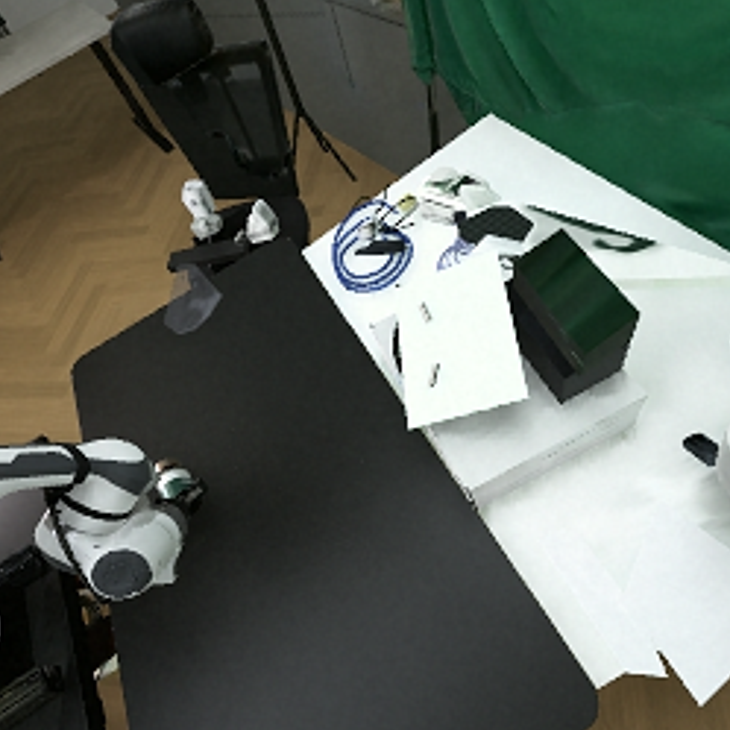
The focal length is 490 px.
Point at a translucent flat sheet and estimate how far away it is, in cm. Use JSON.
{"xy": [200, 294], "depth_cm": 134.5}
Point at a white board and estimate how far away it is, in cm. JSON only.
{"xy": [461, 318], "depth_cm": 87.9}
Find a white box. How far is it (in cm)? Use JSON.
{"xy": [555, 432], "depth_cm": 84.0}
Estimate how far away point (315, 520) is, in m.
0.951
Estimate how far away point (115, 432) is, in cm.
117.6
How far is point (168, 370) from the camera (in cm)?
124.1
